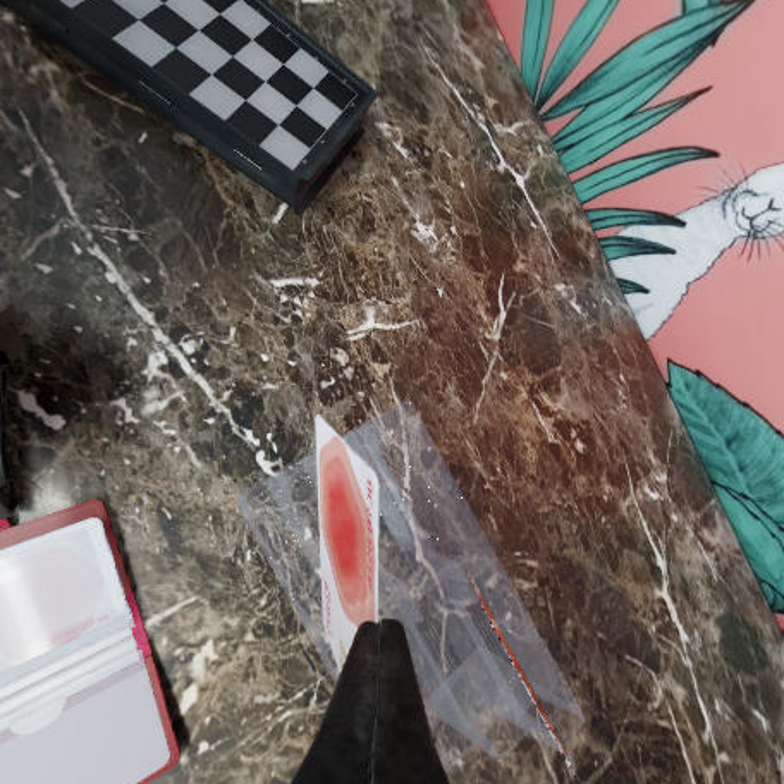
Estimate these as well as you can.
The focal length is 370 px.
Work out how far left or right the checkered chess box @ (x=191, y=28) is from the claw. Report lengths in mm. 145 millimetres to the left
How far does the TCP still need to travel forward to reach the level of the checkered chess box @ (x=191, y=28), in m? 0.285 metres
